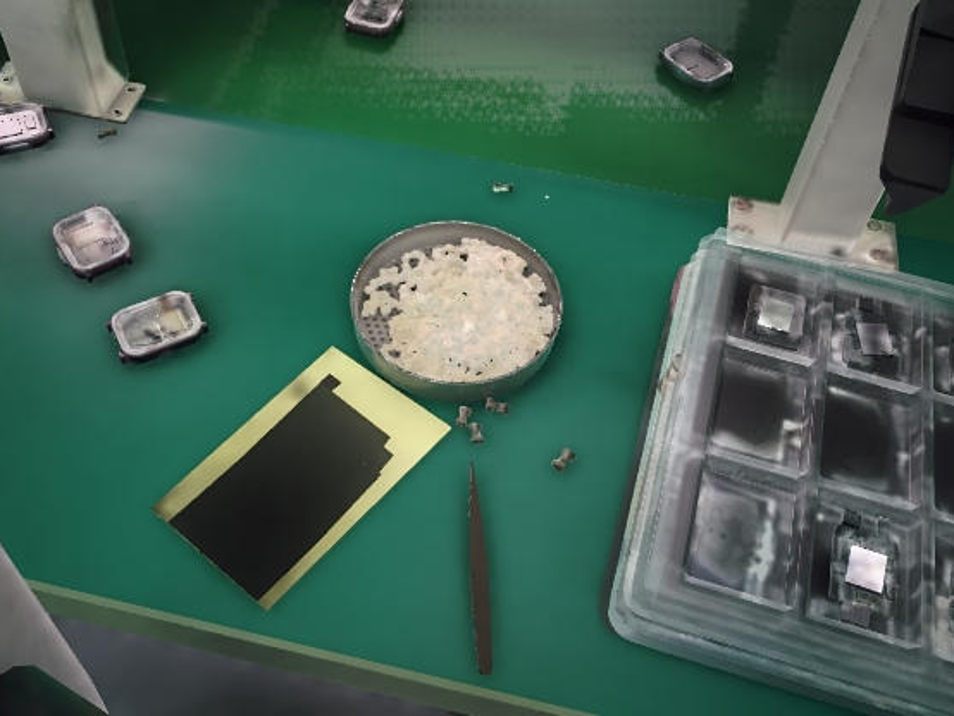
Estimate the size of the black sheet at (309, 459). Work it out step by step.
Physical size ≈ 12.7 cm
Edge pixels: (209, 559), (386, 383)
Size in pixels = √((386 − 209)² + (559 − 383)²) = 250 px
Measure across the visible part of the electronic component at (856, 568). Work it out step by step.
Physical size ≈ 2.9 cm
Edge pixels: (830, 567), (896, 571)
Size in pixels = √((896 − 830)² + (571 − 567)²) = 66 px
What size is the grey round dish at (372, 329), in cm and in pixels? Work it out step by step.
Physical size ≈ 11.7 cm
Edge pixels: (351, 311), (562, 311)
Size in pixels = 562 − 351 = 211 px
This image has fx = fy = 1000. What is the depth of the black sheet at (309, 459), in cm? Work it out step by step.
Distance = focal length × physical size ÷ size in pixels = 1000 × 12.7 ÷ 250 = 50.8 cm
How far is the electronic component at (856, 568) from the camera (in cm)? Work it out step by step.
Distance = focal length × physical size ÷ size in pixels = 1000 × 2.9 ÷ 66 = 43.9 cm
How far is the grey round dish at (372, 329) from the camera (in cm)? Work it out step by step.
Distance = focal length × physical size ÷ size in pixels = 1000 × 11.7 ÷ 211 = 55.5 cm
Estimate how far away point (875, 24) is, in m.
0.48
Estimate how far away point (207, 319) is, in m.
0.56
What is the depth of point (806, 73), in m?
0.72
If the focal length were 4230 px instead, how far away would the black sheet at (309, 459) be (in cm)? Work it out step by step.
Distance = focal length × physical size ÷ size in pixels = 4230 × 12.7 ÷ 250 = 214.9 cm
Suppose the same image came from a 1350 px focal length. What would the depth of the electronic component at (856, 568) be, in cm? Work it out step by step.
Distance = focal length × physical size ÷ size in pixels = 1350 × 2.9 ÷ 66 = 59.3 cm
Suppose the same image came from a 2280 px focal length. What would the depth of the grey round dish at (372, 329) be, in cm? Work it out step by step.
Distance = focal length × physical size ÷ size in pixels = 2280 × 11.7 ÷ 211 = 126.4 cm
